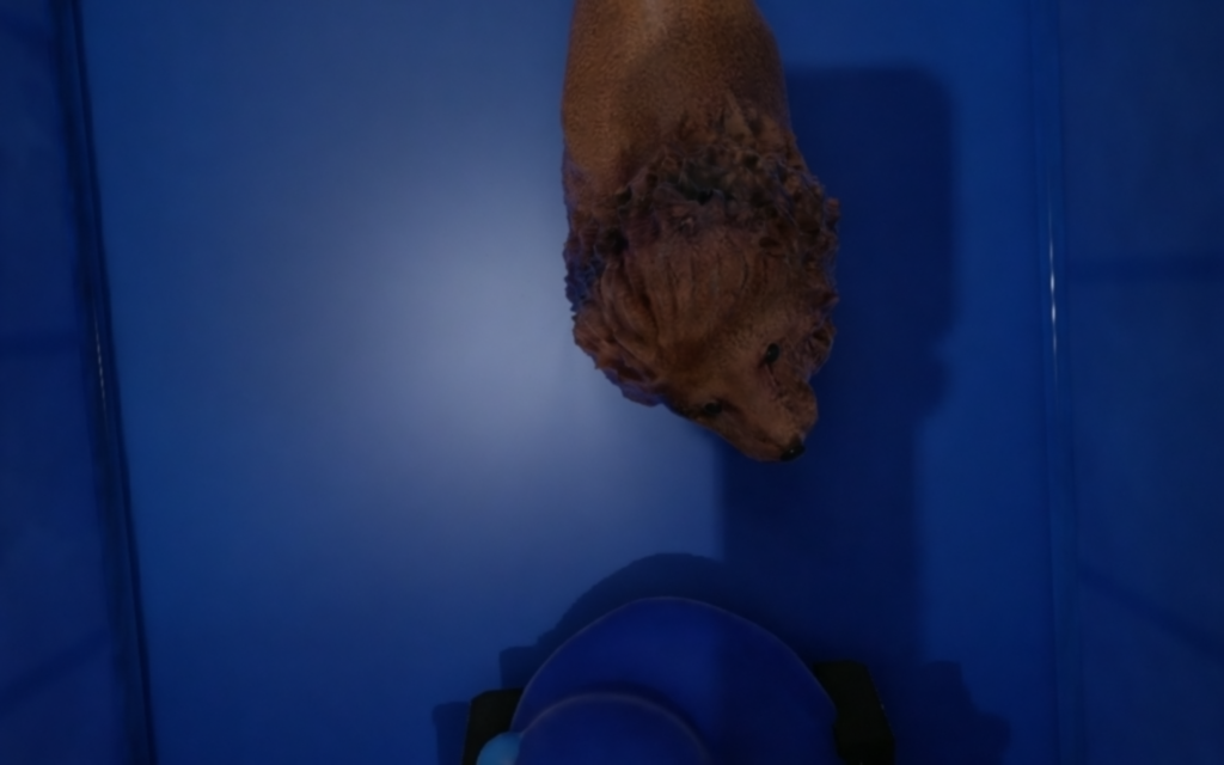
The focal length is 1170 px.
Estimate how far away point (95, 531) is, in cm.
18.8
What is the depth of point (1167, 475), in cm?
15.4
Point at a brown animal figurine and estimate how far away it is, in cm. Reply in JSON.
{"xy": [686, 200], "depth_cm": 12.2}
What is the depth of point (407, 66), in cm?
18.8
